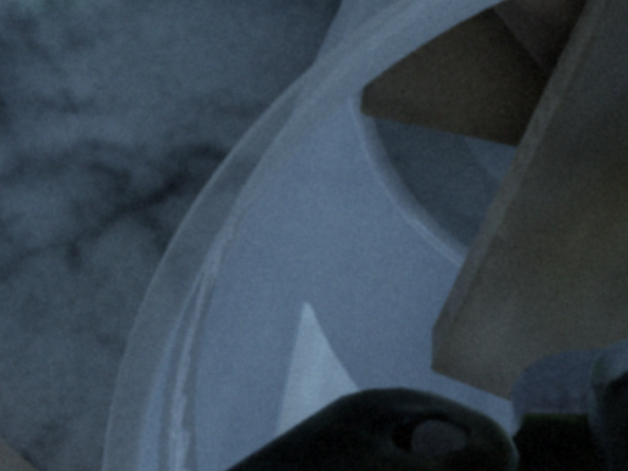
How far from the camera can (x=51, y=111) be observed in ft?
0.96

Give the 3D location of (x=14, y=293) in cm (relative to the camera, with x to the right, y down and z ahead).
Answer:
(-4.9, 1.0, 30.5)

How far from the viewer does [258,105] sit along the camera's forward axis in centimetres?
29.0

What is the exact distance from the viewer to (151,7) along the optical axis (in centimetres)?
28.4

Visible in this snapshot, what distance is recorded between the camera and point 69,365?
0.31 meters

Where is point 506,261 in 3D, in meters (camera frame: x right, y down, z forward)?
(0.026, 0.003, 0.246)

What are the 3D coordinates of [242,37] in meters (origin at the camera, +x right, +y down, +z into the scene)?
(-0.011, -0.030, 0.285)

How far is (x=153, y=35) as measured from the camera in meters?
0.29

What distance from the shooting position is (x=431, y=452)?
0.12 meters

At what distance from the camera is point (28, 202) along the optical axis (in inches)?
11.76

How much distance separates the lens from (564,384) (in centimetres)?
13.7

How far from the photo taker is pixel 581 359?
0.461ft
